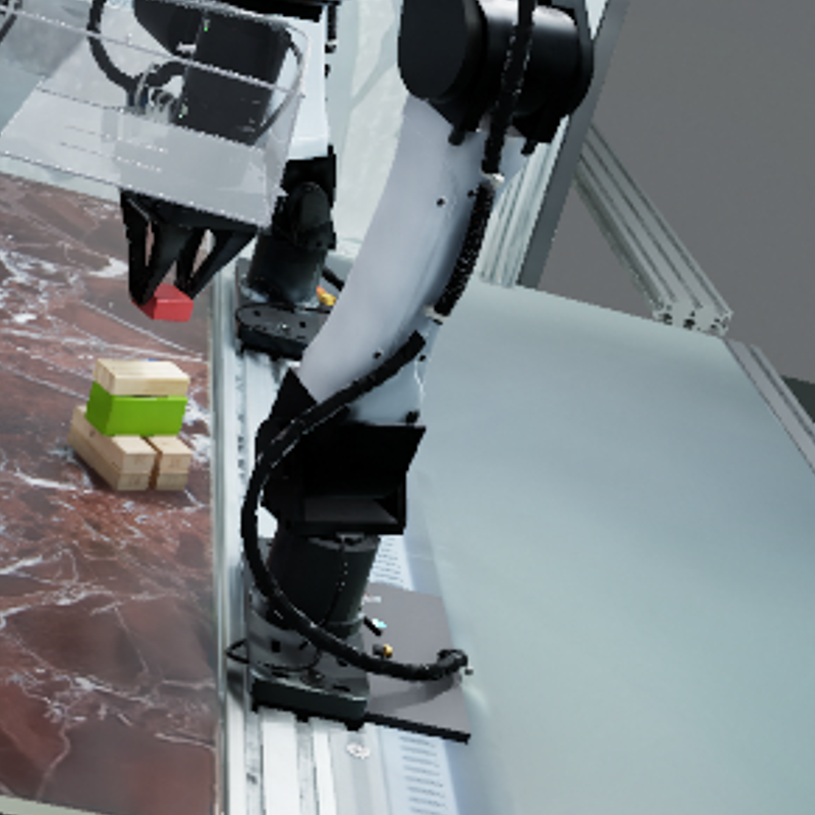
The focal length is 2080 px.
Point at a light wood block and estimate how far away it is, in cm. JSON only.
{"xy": [152, 371], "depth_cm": 143.2}
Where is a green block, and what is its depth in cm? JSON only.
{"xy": [155, 424], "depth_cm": 143.8}
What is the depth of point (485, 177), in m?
1.159
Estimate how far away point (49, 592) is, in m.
1.249
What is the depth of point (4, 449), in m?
1.418
